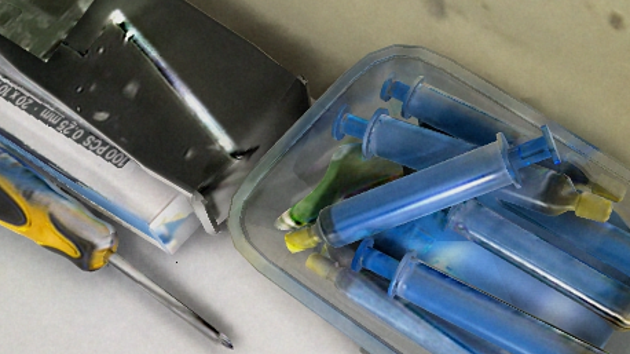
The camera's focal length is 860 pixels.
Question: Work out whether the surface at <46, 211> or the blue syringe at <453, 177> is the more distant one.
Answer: The surface at <46, 211>

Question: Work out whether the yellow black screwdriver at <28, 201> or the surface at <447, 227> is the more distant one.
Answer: The yellow black screwdriver at <28, 201>

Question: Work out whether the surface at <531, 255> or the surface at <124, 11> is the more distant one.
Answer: The surface at <124, 11>

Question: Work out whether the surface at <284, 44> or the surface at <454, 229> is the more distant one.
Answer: The surface at <284, 44>

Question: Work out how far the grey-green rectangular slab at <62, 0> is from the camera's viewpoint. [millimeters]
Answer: Roughly 407 millimeters

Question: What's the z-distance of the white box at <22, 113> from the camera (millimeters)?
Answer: Roughly 403 millimeters

